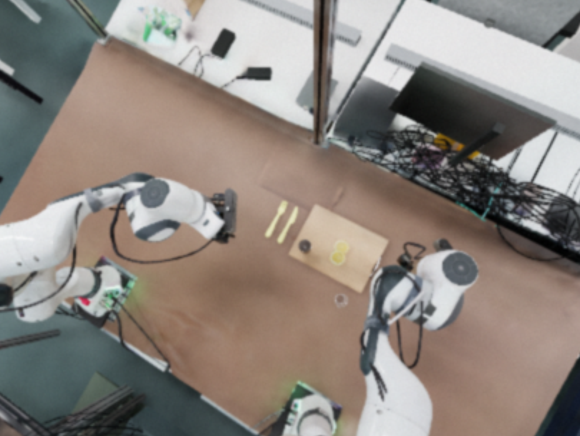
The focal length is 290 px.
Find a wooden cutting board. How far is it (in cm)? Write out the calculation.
Location: (357, 268)
Edge pixels: (325, 275), (352, 221)
Apparent size = sqrt((352 - 325)^2 + (275 - 221)^2) = 60 px
True size: about 24.3 cm
Distance = focal length * true size / apparent size = 290 * 24.3 / 60 = 117.5 cm
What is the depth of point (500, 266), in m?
1.113
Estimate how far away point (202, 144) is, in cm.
130.3
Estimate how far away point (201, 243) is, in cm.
126.7
